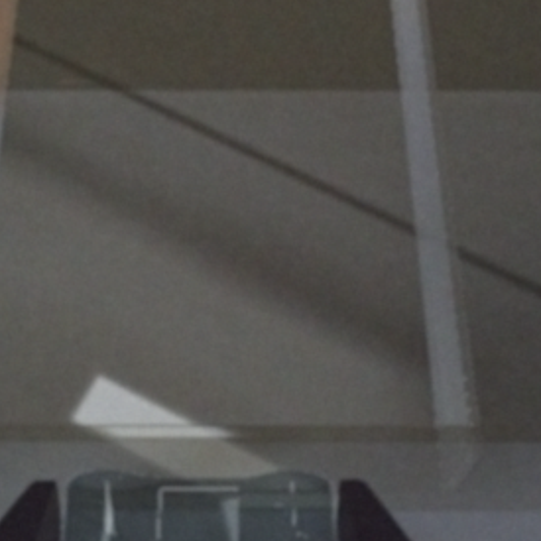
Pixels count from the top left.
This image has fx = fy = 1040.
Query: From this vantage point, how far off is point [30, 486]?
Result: roughly 123 mm
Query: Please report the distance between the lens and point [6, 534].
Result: roughly 111 mm
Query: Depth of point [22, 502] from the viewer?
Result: roughly 119 mm
